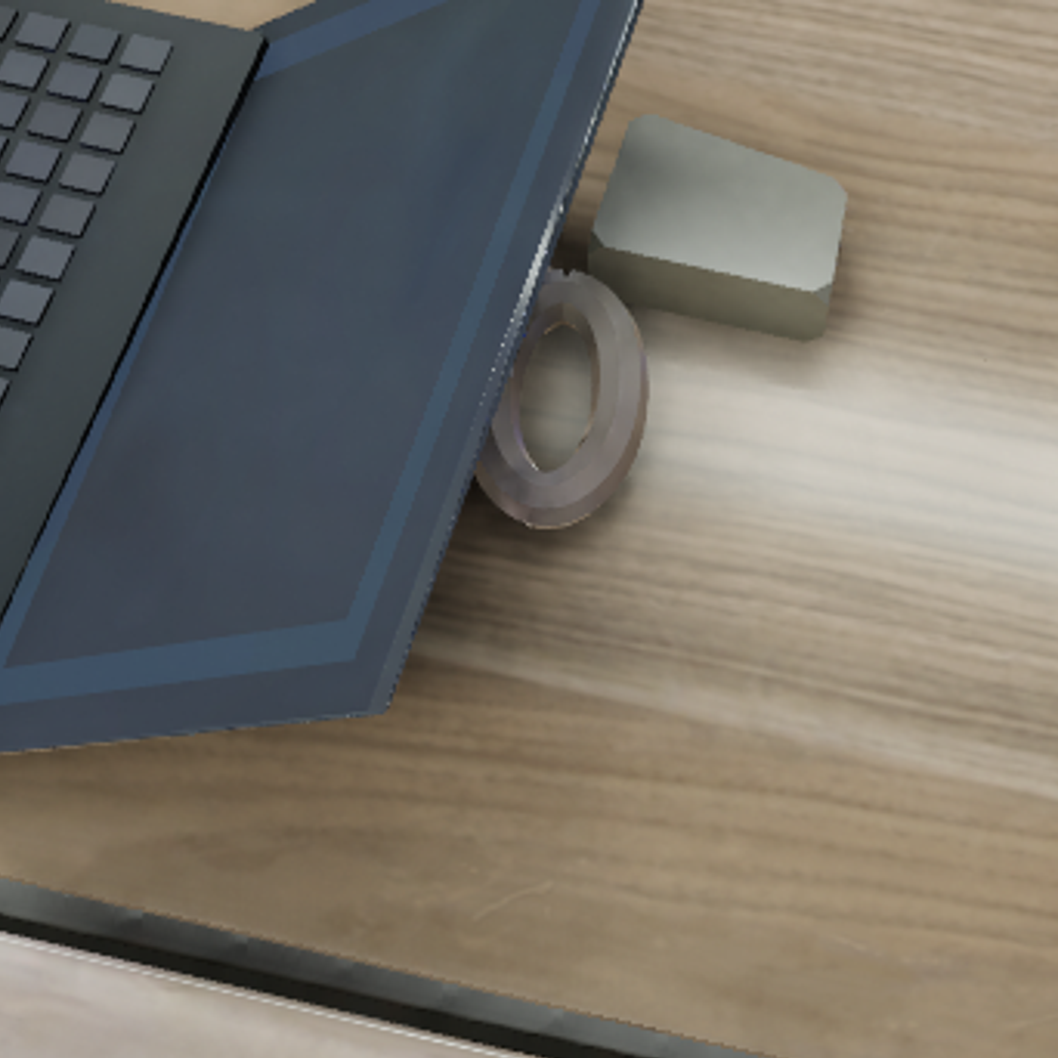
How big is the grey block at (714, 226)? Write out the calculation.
Actual size ≈ 6.9 cm
Endpoints: (603, 199), (838, 258)
Apparent size = √((838 - 603)² + (258 - 199)²) = 242 px
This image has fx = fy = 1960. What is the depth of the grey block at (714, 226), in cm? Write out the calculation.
Distance from the camera = focal length × actual size / apparent size = 1960 × 6.9 / 242 = 55.9 cm
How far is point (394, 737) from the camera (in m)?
0.51
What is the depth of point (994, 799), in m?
0.51
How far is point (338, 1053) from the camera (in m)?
0.44
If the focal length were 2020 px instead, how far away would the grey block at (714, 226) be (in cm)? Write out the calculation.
Distance from the camera = focal length × actual size / apparent size = 2020 × 6.9 / 242 = 57.6 cm
